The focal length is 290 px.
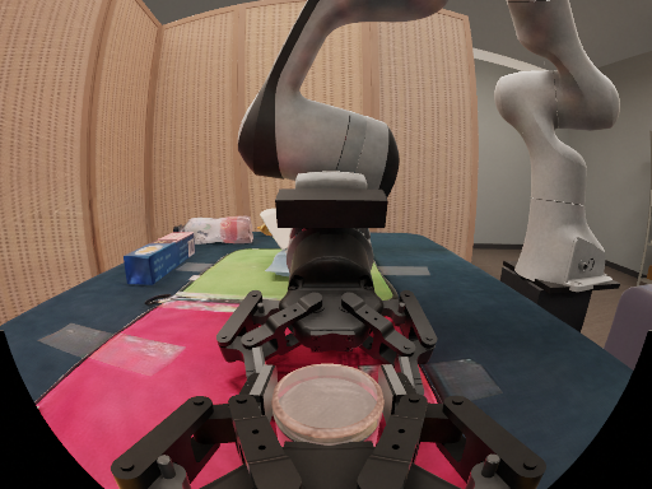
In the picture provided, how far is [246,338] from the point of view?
189 mm

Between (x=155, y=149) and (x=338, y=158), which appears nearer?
(x=338, y=158)

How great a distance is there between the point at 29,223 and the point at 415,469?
0.95 meters

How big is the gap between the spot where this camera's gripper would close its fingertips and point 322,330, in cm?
5.2

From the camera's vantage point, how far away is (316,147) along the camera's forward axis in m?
0.28

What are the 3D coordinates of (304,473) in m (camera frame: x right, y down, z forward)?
(-0.006, 0.069, 0.070)

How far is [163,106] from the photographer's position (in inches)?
44.19

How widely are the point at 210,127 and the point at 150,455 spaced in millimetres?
1293

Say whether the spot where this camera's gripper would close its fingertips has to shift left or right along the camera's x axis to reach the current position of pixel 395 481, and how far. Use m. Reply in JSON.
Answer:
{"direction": "right", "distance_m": 0.017}

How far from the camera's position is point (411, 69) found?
1.02m

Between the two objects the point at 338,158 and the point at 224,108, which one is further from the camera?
the point at 224,108

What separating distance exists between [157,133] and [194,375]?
52.40 inches

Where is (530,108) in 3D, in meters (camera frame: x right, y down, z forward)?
(0.351, -0.233, 0.380)

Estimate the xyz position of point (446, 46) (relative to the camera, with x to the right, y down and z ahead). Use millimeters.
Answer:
(531, -873, 1011)

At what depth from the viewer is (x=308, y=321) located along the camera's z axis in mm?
208

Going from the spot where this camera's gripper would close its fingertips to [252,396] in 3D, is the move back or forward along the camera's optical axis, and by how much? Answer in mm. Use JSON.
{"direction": "back", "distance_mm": 38}

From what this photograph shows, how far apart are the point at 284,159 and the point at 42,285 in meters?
0.83

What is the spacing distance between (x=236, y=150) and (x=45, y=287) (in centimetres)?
89.5

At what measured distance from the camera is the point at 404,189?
3.702ft

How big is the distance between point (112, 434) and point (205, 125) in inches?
49.63

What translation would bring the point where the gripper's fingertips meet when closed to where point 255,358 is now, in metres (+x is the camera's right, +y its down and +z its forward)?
(-0.047, -0.003, 0.026)

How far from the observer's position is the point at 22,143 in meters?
0.44

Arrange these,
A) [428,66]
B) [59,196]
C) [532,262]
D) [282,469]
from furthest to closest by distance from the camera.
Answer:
[428,66]
[59,196]
[532,262]
[282,469]

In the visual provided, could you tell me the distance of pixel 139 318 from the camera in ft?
0.92

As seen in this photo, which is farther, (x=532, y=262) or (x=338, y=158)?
(x=532, y=262)

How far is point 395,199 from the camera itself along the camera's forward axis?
113.3cm

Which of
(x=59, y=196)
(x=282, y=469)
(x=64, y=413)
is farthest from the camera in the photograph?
(x=59, y=196)
